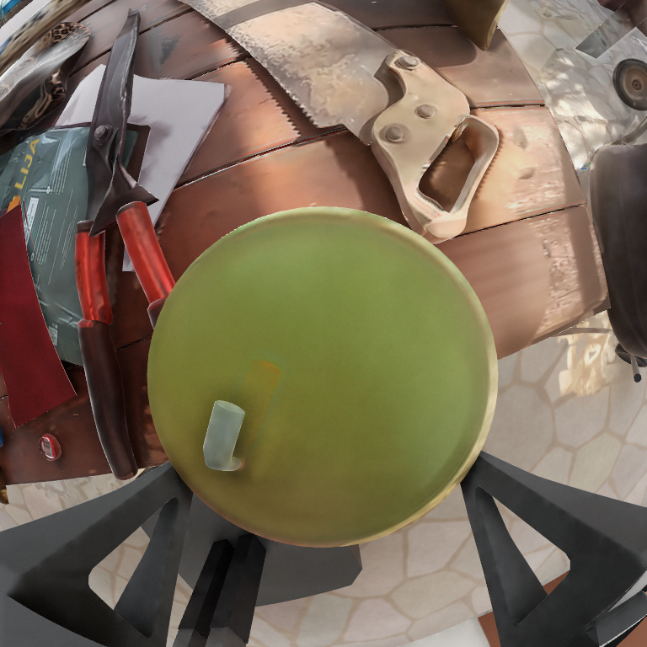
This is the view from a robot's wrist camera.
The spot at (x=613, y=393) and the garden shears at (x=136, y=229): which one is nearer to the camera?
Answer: The garden shears at (x=136, y=229)
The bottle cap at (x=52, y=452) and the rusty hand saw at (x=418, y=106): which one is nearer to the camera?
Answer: The rusty hand saw
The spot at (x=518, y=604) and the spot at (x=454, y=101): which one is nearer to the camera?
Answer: The spot at (x=518, y=604)
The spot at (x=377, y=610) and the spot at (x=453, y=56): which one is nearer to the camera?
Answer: The spot at (x=453, y=56)
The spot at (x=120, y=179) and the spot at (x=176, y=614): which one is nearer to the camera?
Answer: The spot at (x=120, y=179)
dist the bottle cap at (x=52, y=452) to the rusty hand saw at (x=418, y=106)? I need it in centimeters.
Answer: About 47.1 centimeters
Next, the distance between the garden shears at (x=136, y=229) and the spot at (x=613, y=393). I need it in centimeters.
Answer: About 177.3 centimeters
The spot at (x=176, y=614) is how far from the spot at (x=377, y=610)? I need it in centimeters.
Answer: About 103.3 centimeters
